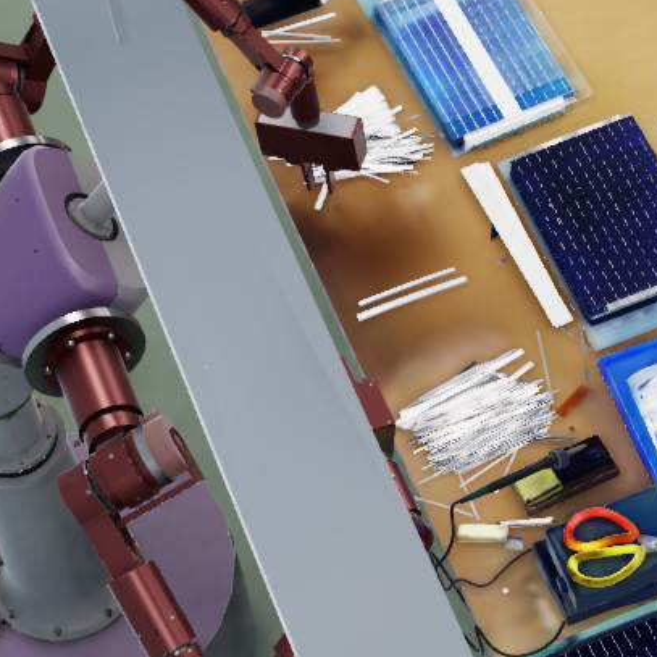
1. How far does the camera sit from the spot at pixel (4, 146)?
13.6 ft.
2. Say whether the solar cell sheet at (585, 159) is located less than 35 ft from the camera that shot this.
Yes.
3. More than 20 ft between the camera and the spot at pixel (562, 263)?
No.
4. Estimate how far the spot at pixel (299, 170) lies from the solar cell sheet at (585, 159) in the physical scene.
1.5 ft.
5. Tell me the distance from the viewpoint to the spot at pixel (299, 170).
15.2 ft.
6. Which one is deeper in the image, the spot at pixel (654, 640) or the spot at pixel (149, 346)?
The spot at pixel (149, 346).
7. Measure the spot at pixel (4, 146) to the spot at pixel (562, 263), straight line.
2.9 ft.
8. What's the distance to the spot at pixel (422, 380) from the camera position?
14.4 ft.
